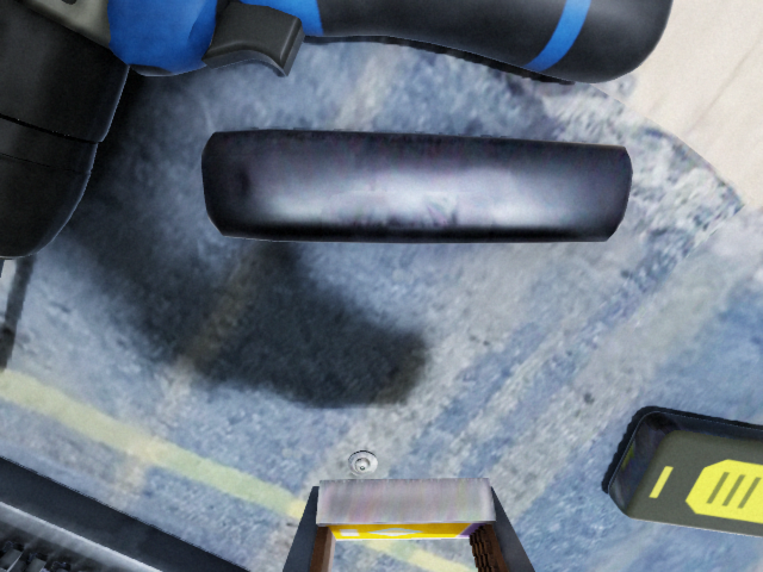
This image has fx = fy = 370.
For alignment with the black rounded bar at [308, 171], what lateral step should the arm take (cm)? 3.5cm to the left
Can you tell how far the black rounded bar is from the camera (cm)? 14.4cm
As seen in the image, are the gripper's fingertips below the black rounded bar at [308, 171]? Yes
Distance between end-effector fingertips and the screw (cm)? 8.1cm
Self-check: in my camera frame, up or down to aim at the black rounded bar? Up
